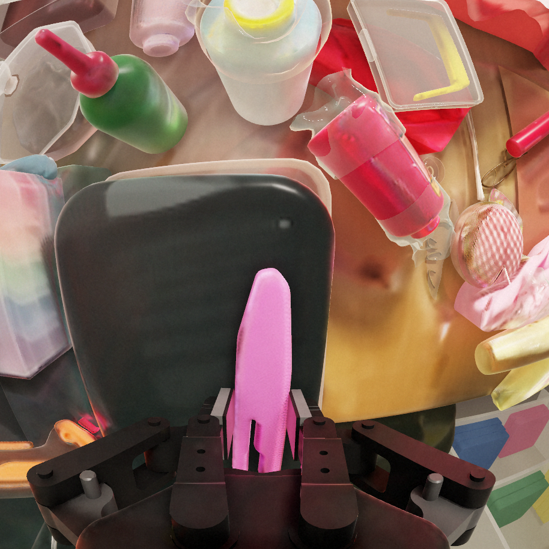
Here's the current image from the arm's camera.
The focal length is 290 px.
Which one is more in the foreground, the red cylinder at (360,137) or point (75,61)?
point (75,61)
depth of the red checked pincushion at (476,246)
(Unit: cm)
approx. 18.9 centimetres
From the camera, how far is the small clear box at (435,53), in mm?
approx. 131 millimetres
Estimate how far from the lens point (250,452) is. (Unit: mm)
approx. 159 millimetres
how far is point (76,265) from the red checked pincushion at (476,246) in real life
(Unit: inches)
approx. 10.4 inches
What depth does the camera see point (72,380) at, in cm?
approx. 16.5 centimetres
